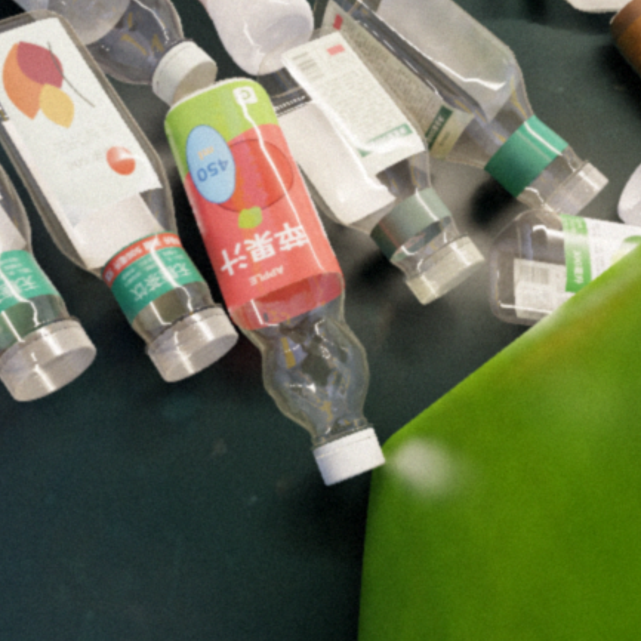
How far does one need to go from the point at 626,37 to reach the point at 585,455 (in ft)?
1.325

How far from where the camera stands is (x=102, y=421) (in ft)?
1.002

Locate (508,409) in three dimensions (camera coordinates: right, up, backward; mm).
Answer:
(50, -24, -168)

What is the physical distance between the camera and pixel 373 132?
32.1 centimetres

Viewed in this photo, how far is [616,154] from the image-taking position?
42.6cm

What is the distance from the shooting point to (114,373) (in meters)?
0.314

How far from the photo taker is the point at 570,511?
130mm

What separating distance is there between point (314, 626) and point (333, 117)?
9.80 inches

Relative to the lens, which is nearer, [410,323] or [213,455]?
[213,455]

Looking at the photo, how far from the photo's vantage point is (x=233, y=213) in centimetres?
29.3

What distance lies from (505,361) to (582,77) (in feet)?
1.144

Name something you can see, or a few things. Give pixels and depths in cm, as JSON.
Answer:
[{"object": "plastic bottle", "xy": [324, 366], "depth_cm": 27.8}]

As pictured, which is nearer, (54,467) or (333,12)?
(54,467)

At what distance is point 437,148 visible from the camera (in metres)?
0.373

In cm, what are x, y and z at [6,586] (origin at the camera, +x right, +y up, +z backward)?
(-13.9, -11.8, -27.5)

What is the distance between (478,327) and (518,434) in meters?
0.208

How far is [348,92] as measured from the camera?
0.327 m

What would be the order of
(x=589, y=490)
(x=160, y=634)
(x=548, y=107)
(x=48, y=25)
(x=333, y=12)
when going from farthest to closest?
(x=548, y=107), (x=333, y=12), (x=48, y=25), (x=160, y=634), (x=589, y=490)
